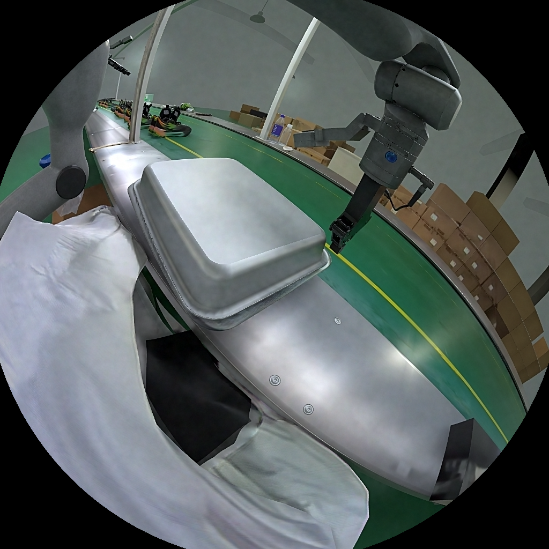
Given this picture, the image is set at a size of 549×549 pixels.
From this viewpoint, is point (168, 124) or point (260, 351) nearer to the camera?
point (260, 351)

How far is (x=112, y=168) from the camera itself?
1.314ft

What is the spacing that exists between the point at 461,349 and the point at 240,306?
2.644 ft

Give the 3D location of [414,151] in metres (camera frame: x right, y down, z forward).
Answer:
(0.145, -0.128, 0.142)

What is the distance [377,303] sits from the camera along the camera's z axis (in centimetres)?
43.9

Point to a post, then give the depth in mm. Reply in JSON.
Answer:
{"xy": [135, 112], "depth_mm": 477}

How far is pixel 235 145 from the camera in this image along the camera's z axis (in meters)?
0.941

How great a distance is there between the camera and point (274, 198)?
0.329 metres

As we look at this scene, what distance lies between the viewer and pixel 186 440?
0.156 meters

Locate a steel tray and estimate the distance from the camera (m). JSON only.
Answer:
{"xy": [210, 236], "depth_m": 0.211}

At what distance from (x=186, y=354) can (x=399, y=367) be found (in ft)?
1.217

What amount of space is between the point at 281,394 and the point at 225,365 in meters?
0.082

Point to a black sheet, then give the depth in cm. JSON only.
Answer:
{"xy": [188, 373], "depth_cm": 22.1}

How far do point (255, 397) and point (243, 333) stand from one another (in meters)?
0.090

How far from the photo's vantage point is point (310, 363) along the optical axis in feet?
0.841

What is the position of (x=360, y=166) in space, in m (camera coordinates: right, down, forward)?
(0.102, -0.128, 0.196)

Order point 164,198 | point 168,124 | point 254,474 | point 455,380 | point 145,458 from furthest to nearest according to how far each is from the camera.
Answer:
point 168,124, point 455,380, point 164,198, point 254,474, point 145,458

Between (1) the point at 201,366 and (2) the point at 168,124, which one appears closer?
(1) the point at 201,366

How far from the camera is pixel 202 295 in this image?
19.6 centimetres

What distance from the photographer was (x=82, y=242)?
191mm
